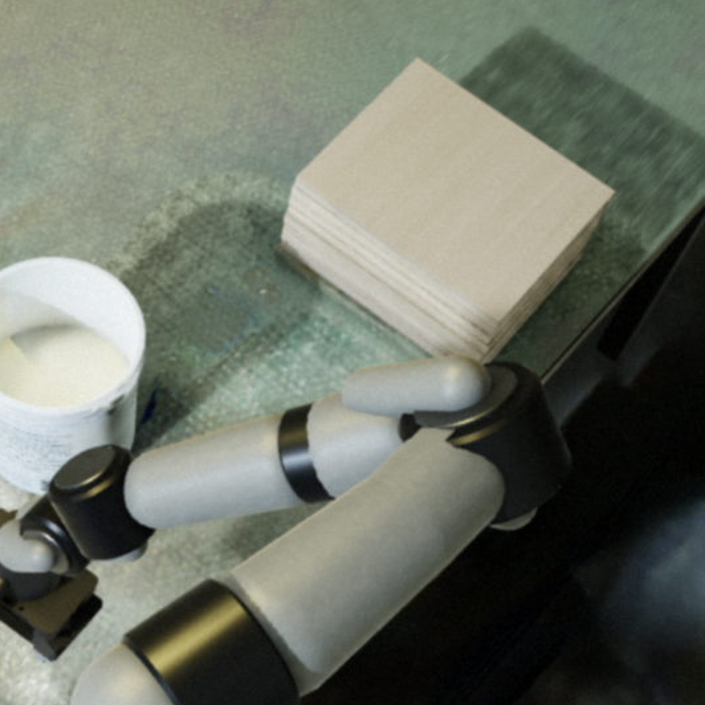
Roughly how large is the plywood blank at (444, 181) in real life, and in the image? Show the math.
Real size ≈ 24.3 cm
Edges: (356, 118), (556, 261)
Size in the image = √((556 − 356)² + (261 − 118)²) = 246 px
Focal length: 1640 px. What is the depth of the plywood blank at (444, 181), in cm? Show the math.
Depth = focal length × real size ÷ size in the image = 1640 × 24.3 ÷ 246 = 162.0 cm
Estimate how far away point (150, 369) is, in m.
1.635
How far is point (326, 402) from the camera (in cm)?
103.2
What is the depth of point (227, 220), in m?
1.718
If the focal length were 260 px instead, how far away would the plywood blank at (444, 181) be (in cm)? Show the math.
Depth = focal length × real size ÷ size in the image = 260 × 24.3 ÷ 246 = 25.7 cm
